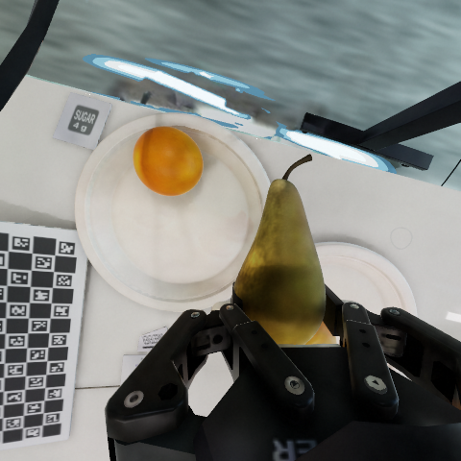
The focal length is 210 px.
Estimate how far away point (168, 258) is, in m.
0.26
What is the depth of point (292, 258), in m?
0.12
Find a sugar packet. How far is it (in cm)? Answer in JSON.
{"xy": [87, 115], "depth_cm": 22.6}
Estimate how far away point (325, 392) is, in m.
0.07
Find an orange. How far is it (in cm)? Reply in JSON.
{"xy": [175, 164], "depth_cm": 18.8}
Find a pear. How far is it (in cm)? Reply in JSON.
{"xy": [281, 292], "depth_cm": 12.0}
